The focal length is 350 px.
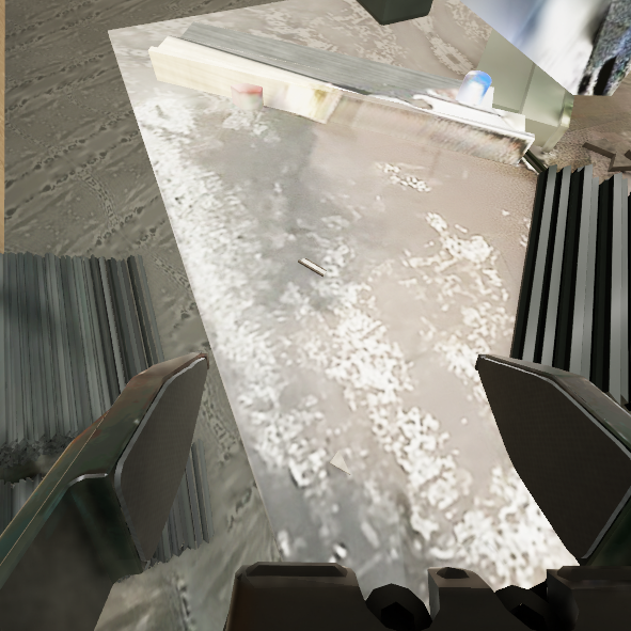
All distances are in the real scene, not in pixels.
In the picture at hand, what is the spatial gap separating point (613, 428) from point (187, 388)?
89mm

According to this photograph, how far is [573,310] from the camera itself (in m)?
0.27

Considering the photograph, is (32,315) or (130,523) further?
(32,315)

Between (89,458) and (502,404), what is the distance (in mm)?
96

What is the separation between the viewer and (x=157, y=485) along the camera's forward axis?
7.0 cm

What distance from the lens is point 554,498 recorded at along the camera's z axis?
7.5 cm

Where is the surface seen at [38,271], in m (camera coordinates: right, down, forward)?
(-0.811, -0.126, 1.002)

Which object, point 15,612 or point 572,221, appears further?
point 572,221

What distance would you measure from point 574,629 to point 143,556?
0.07m

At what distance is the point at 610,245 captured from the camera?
1.007 feet

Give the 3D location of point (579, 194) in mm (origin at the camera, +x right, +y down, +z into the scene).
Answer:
(246, -112, 334)

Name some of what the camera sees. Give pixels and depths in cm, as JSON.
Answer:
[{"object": "long grey strip", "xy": [92, 299], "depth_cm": 102.9}, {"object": "long dark strip", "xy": [580, 196], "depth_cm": 33.1}]

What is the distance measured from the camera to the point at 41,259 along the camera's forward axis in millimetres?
1020

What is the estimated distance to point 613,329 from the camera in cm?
26.8

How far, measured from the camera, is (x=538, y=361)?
26.7cm

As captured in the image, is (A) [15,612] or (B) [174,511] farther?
(B) [174,511]

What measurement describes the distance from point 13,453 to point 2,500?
133mm

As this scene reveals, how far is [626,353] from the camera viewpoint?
0.27m
